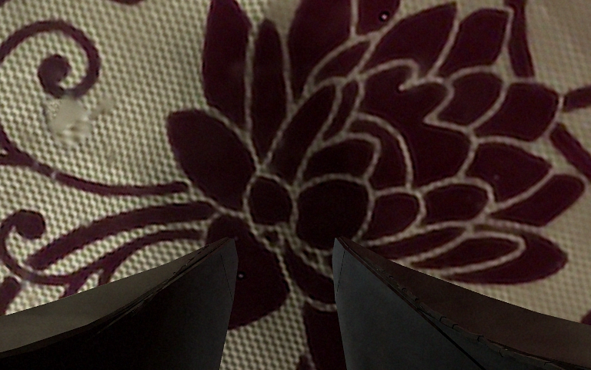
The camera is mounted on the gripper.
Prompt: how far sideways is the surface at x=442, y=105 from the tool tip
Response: 5.8 cm right

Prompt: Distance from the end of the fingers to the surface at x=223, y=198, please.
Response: ~3.4 cm

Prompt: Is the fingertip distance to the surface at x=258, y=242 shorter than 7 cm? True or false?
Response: true

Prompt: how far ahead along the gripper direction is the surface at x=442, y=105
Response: ~4.6 cm

